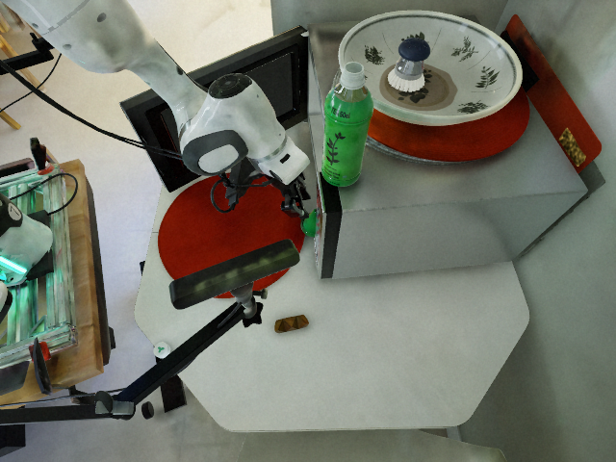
Prompt: Under 12 in from the camera, the green bottle at (339, 106)?
Response: No.

Prompt: Along the viewing direction, how far away is the surface at (240, 81)? Give it in inches.
Response: Roughly 22.2 in.

Prompt: How far apart are the surface at (87, 181) and the green bottle at (339, 106) in real space, point to point? Give it in inches.
Response: Roughly 35.1 in.

